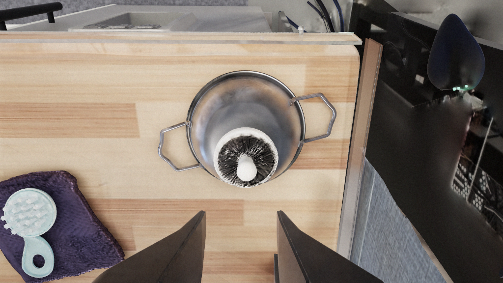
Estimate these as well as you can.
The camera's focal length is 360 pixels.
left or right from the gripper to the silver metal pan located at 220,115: Left.
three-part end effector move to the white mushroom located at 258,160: Right: 0.010 m, up: 0.018 m, forward: 0.078 m.
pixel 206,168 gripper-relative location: Left: 0.031 m, up: 0.006 m, forward: 0.118 m.
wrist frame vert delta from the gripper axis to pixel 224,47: Up: 0.099 m.
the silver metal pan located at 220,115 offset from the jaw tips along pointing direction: 0.094 m.
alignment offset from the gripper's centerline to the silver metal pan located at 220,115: Left: 0.018 m, up: 0.049 m.
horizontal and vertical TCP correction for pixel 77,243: Left: 0.156 m, down: 0.071 m.
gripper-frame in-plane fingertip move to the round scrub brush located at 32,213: Left: 0.172 m, down: 0.031 m.
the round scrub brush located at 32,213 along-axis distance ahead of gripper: 0.116 m.
